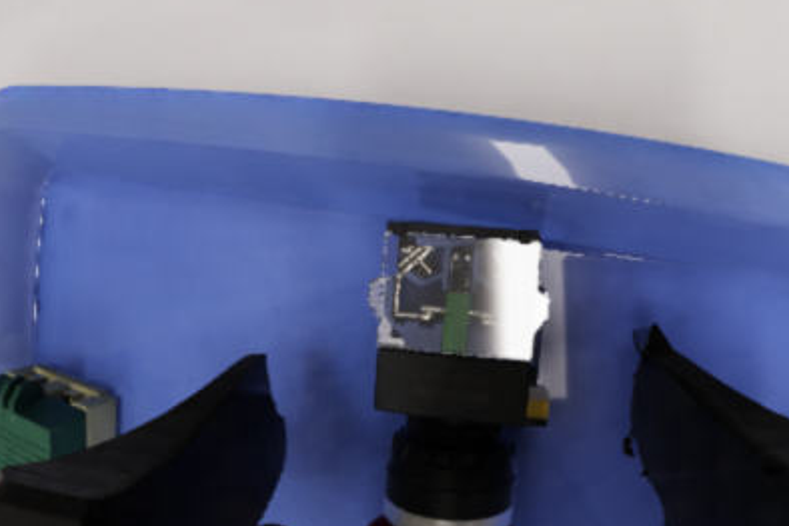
The horizontal and vertical correction to target the spot at pixel 253,45 is 58 millimetres to the left and 72 millimetres up.
The horizontal and vertical correction to target the spot at pixel 281,195 is 45 millimetres to the left and 33 millimetres up.
In the gripper's forward direction, the gap from the tips to the spot at pixel 253,45 measures 59 millimetres.
The forward offset of the spot at pixel 281,195 from the gripper's fingertips along the gripper's axis is 37 millimetres.
